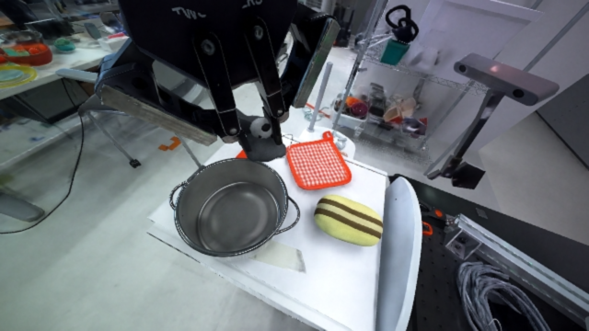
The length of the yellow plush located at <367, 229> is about 8 centimetres.
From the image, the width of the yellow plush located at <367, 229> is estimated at 5 centimetres.
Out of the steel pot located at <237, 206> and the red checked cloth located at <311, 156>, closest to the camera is the steel pot.
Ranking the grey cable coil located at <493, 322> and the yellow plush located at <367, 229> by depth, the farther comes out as the grey cable coil.
